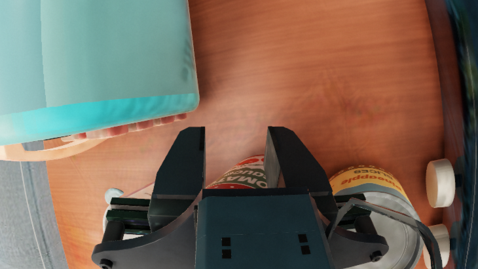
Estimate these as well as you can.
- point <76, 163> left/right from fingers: 15.0 centimetres left
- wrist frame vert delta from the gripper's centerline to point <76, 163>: 10.4 centimetres down
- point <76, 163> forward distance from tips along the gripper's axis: 10.1 centimetres
